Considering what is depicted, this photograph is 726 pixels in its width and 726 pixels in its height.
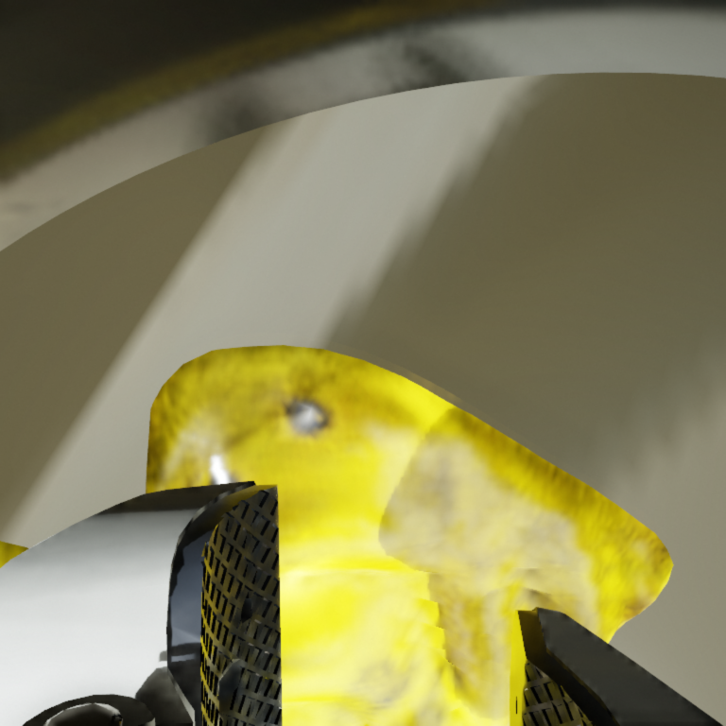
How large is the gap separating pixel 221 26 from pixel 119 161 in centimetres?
2.6

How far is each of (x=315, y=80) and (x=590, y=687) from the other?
7.7 cm

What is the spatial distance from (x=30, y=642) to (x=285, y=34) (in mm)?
69

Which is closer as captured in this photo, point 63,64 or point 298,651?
point 63,64

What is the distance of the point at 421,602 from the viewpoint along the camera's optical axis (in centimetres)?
12.3

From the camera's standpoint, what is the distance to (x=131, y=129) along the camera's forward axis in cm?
9.0

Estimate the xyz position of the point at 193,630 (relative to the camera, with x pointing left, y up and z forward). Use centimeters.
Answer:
(1.3, -2.1, 5.2)

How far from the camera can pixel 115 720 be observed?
0.04 metres

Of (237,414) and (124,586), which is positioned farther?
(237,414)

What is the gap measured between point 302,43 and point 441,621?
0.10 m

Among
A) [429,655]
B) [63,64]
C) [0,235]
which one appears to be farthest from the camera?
[429,655]

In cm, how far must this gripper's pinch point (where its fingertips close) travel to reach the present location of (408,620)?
2.6

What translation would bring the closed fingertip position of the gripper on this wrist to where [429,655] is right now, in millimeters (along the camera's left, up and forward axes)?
(-8, -13, 27)

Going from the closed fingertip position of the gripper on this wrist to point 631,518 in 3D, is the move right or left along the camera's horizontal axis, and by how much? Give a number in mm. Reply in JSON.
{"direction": "right", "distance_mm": 45}

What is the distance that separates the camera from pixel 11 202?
0.10m

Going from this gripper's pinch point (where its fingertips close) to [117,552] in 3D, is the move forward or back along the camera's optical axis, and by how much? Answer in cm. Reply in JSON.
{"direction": "back", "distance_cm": 4.1}

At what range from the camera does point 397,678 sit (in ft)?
0.40

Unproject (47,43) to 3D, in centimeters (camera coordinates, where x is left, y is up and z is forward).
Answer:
(3.0, 3.1, 6.6)

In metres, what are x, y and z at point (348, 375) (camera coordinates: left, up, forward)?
(0.002, -0.002, 0.108)

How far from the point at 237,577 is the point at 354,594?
56 millimetres

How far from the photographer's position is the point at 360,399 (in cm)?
10.7

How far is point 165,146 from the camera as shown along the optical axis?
93mm

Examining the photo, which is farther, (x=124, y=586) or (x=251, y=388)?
(x=251, y=388)

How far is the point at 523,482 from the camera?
0.12 meters

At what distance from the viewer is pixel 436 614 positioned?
12.3 centimetres

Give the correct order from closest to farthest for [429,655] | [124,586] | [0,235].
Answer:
1. [124,586]
2. [0,235]
3. [429,655]

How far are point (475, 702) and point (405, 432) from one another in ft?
0.17
